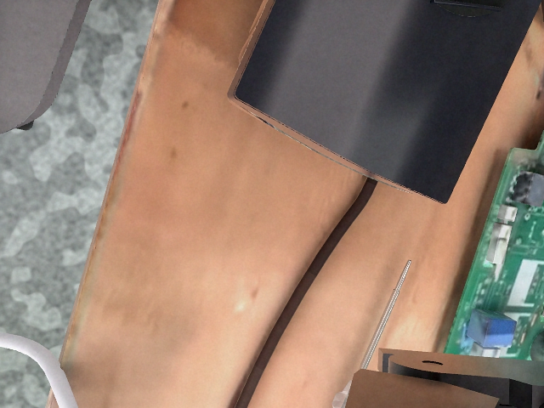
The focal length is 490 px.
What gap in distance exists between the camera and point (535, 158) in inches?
8.37

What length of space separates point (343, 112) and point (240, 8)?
7.5cm

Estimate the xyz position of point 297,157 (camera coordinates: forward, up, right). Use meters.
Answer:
(0.189, 0.018, 0.010)

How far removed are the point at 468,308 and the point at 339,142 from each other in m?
0.139

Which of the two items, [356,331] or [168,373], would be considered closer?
[168,373]

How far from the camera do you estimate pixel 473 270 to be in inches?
8.51

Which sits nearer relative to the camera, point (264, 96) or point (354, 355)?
point (264, 96)

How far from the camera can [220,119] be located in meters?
0.176

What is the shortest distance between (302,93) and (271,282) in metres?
0.098

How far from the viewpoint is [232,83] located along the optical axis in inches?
4.74

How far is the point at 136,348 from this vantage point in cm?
18.2

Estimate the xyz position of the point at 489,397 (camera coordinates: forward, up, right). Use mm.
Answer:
(59, -23, 26)

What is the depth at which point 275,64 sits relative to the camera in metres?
0.115

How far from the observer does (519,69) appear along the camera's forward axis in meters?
0.216

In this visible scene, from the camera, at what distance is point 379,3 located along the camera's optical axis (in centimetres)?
11.7

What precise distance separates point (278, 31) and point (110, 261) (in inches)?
4.00

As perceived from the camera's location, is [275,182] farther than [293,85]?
Yes
